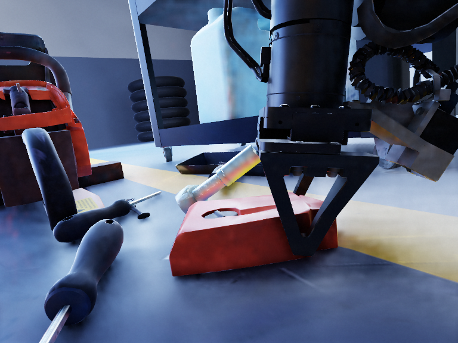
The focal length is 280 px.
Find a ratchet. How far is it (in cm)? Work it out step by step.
Position in the image: (189, 198)
Opposite edges: (178, 205), (257, 153)
Apparent size = sqrt((257 - 178)^2 + (205 - 153)^2) = 95 px
Real size: about 10.1 cm
Distance from the camera = focal length * real size / apparent size = 280 * 10.1 / 95 = 29.8 cm
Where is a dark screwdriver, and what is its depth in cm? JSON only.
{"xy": [80, 293], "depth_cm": 15.6}
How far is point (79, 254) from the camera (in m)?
0.20
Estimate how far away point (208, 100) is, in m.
0.68
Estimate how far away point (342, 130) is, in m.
0.17
